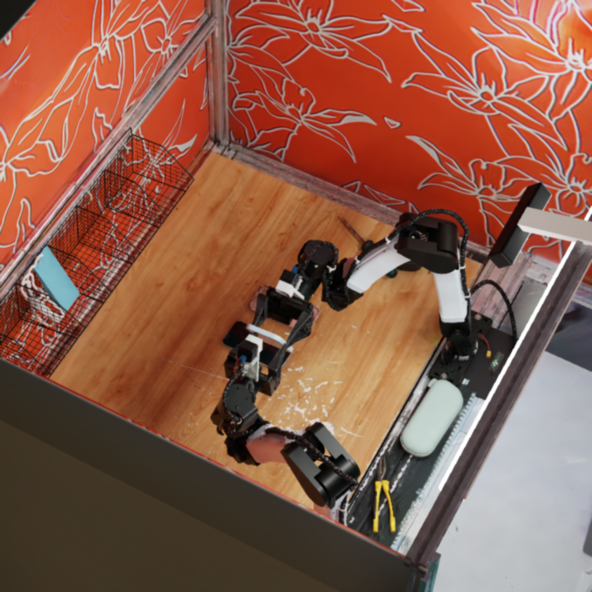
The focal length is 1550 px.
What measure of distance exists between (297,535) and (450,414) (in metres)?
1.11

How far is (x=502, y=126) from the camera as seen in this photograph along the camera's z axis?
327.8 centimetres

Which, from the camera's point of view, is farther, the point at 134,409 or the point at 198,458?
the point at 134,409

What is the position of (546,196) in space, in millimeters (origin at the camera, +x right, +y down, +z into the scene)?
(404, -160, 2501)

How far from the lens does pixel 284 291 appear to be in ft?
10.12

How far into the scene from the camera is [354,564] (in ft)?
7.21

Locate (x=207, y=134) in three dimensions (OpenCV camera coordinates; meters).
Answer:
(-0.214, -0.391, 3.746)

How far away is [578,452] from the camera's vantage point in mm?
3270

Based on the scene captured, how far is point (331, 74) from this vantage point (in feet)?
11.24

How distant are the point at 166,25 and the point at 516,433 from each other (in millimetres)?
1138

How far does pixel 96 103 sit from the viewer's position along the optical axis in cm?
310.3

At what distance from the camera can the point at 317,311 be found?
345.8 centimetres

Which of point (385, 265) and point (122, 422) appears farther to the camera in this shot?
point (385, 265)

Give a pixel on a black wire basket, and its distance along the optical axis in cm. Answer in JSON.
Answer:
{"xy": [105, 195], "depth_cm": 324.5}

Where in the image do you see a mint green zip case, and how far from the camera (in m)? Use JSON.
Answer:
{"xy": [429, 432], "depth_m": 3.243}

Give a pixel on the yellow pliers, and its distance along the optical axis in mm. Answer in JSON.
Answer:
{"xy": [379, 470], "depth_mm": 3227}

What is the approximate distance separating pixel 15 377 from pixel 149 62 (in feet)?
3.79

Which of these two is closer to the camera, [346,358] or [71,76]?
[71,76]

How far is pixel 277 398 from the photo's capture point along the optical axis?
131.12 inches

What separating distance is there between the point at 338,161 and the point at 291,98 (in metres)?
0.20
